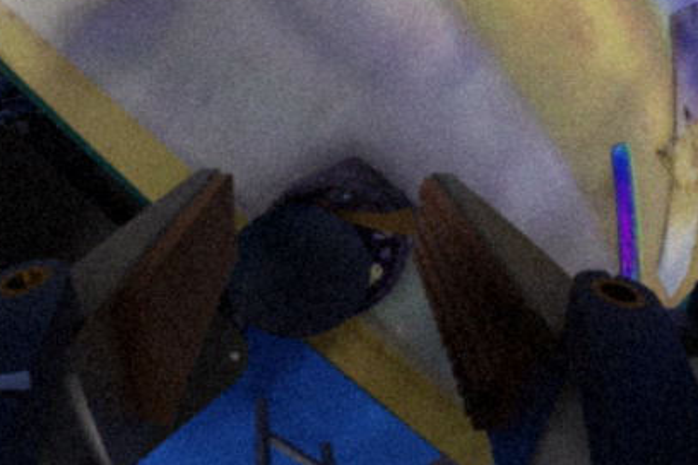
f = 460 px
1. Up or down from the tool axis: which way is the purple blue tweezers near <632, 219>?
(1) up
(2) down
(2)
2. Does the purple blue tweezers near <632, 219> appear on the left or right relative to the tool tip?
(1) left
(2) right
(2)
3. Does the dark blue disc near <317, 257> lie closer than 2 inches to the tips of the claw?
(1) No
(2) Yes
(2)
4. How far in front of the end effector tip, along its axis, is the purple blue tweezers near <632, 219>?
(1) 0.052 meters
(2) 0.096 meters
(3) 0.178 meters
(1)
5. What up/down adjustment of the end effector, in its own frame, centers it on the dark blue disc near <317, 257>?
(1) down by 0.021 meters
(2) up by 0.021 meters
(1)
